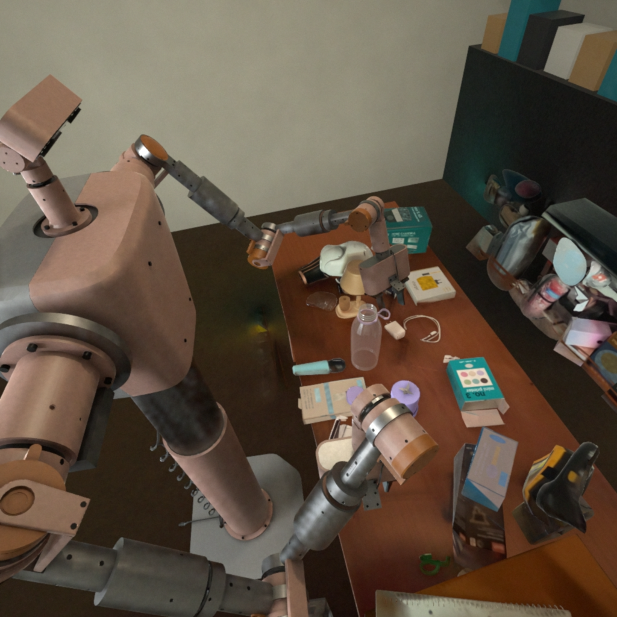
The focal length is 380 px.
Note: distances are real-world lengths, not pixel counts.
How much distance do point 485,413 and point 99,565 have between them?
85.5 centimetres

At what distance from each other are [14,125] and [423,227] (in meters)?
1.158

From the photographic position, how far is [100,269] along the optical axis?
1.551 feet

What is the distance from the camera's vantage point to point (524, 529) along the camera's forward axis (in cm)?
74.8

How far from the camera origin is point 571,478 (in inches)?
25.05

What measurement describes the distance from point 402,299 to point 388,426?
697 mm

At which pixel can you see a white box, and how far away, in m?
(421,284), 1.239 m

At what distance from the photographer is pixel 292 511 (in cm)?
159.8

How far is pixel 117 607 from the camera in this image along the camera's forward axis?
42.2cm

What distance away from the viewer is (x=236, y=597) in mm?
488

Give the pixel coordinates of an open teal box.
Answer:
[474,390]

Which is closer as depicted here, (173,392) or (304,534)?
(304,534)

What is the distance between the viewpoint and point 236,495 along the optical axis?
4.052 feet

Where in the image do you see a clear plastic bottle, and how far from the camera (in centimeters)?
(364, 319), 92.5 centimeters

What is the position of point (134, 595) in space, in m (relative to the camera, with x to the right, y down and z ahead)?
(-0.195, 0.322, 0.423)

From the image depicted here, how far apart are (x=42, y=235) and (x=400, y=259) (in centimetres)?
77.2

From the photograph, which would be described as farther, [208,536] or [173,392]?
[208,536]

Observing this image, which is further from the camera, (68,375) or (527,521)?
(527,521)

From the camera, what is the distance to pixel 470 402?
38.00 inches

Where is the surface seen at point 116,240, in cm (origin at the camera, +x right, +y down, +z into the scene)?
(-26.1, -9.3, 51.3)
